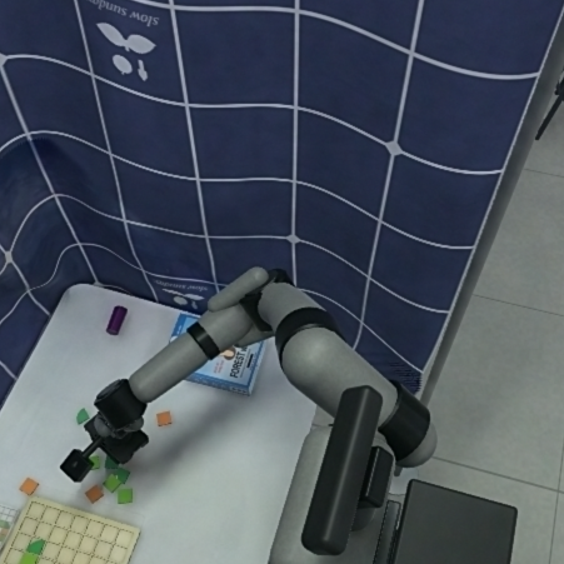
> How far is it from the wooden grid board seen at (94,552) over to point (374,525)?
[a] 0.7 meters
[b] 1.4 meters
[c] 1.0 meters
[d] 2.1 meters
a
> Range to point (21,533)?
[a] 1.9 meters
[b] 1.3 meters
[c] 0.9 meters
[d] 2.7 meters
b
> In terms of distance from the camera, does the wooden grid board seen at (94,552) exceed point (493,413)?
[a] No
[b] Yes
a
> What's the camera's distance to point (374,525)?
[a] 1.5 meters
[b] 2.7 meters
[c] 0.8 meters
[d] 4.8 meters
c
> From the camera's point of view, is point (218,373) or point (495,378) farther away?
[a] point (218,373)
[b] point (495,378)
b
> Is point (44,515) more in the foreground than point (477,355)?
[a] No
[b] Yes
b
